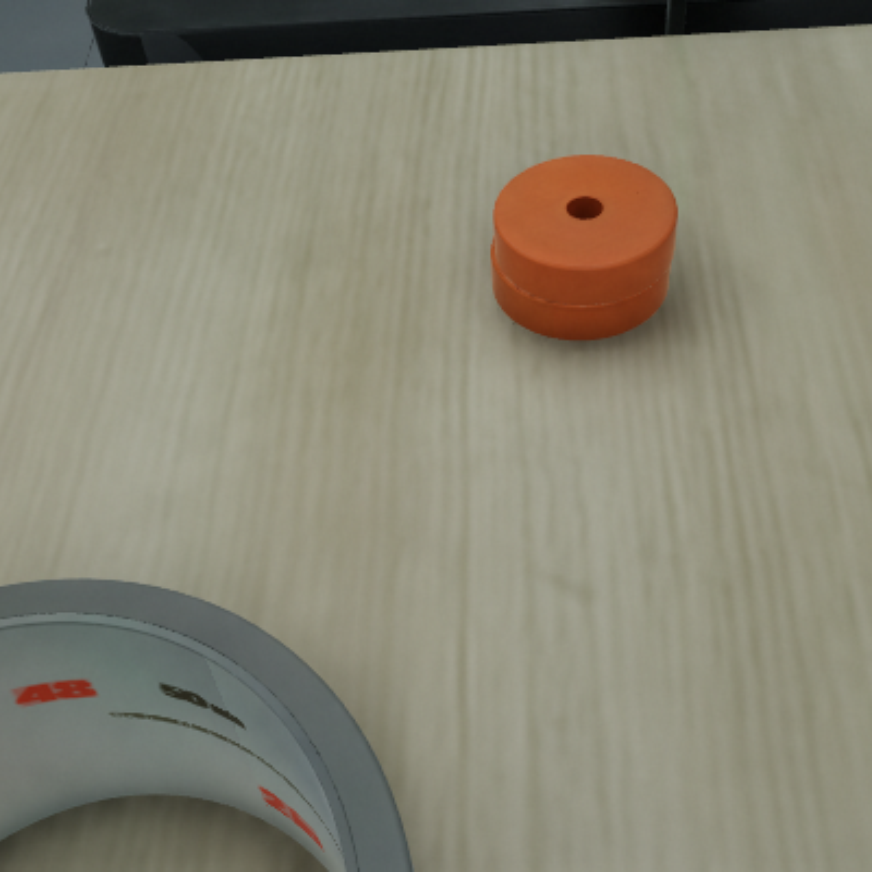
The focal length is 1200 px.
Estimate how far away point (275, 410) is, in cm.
23.8
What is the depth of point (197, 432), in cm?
23.6
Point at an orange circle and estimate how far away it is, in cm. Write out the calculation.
Position in the image: (591, 223)
Endpoints: (492, 229), (675, 229)
Size in pixels = 675 - 492 = 183 px
Actual size ≈ 3.5 cm
Distance = focal length * actual size / size in pixels = 1200 * 3.5 / 183 = 23.0 cm
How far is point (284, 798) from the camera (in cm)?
16.6
